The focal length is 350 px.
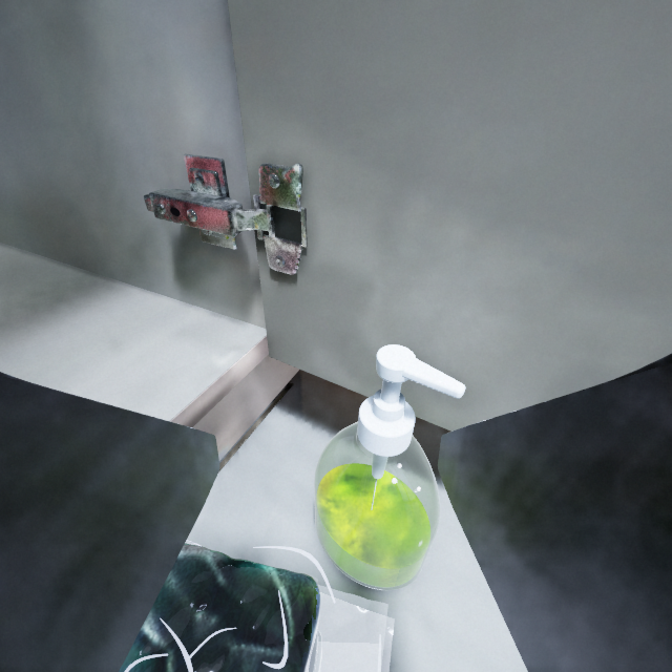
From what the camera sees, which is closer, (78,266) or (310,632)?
(310,632)

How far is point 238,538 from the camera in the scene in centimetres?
25.5

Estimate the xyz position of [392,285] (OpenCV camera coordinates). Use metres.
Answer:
(0.030, -0.027, 0.185)

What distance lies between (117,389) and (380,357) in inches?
6.55

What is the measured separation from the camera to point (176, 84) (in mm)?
193

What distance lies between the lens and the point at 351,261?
0.190 metres

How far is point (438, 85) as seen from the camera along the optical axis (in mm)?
131

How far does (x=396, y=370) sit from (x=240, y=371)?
132 millimetres

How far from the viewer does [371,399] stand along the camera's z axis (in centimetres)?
18.5

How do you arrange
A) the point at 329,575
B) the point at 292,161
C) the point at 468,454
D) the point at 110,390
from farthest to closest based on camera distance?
the point at 329,575, the point at 110,390, the point at 292,161, the point at 468,454

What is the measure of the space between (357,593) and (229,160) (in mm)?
284

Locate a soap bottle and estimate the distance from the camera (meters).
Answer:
(392,473), 0.179 meters

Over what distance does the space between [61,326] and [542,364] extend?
324 mm

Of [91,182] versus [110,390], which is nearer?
[110,390]

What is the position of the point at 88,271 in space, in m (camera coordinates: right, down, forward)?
(-0.241, -0.063, 0.340)

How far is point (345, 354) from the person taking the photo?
9.00 inches

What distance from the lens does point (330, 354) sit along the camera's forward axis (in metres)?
0.236

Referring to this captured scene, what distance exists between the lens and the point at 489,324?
0.555 ft
